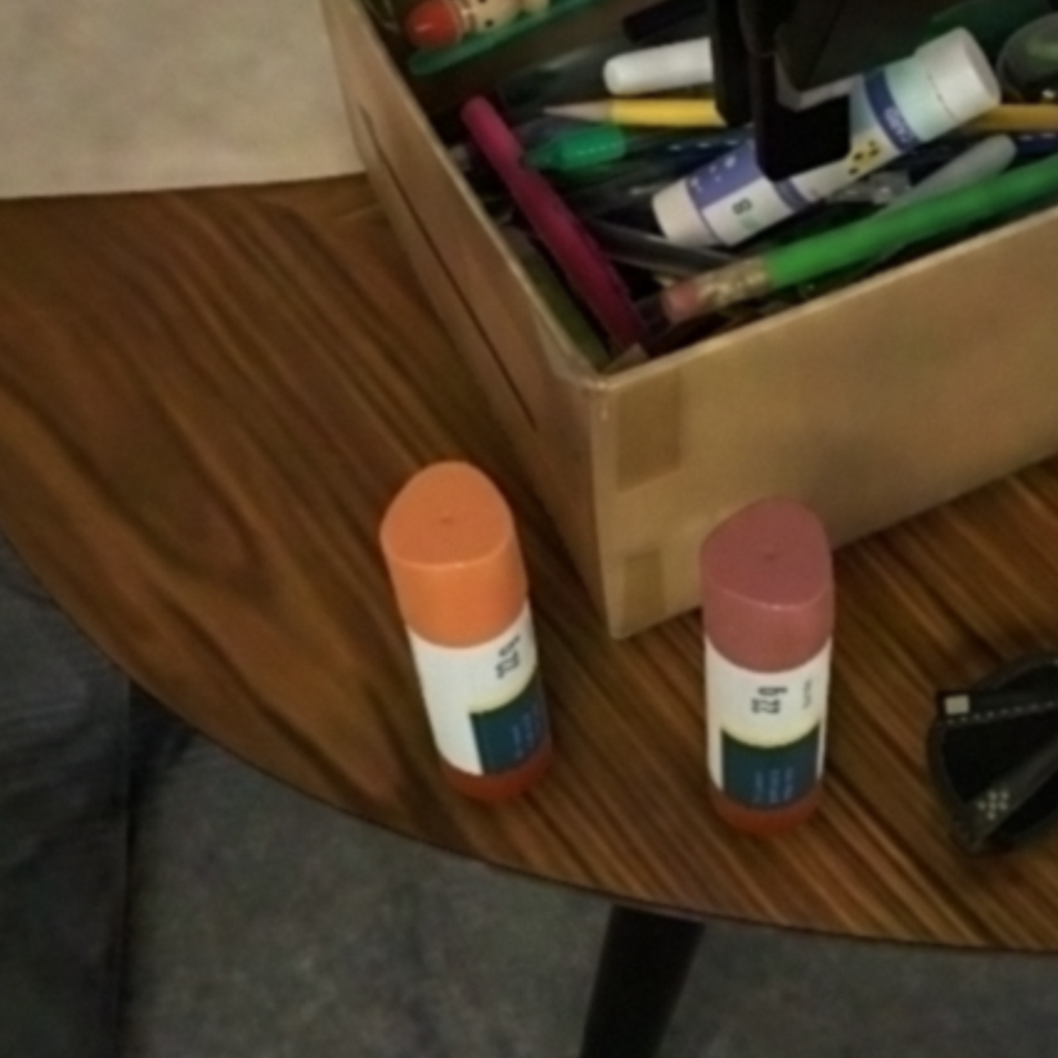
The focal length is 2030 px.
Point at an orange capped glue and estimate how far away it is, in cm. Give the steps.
Location: (468, 689)
Opposite edges: (430, 716), (543, 693)
Apparent size = sqrt((543 - 430)**2 + (716 - 693)**2) = 115 px
Physical size ~ 2.7 cm
Distance = focal length * physical size / apparent size = 2030 * 2.7 / 115 = 47.7 cm
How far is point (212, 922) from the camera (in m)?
0.94
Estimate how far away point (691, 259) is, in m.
0.53
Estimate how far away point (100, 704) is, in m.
0.97
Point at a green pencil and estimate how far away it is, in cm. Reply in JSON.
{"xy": [828, 252], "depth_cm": 49.8}
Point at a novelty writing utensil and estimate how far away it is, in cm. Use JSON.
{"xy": [433, 23], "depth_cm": 55.2}
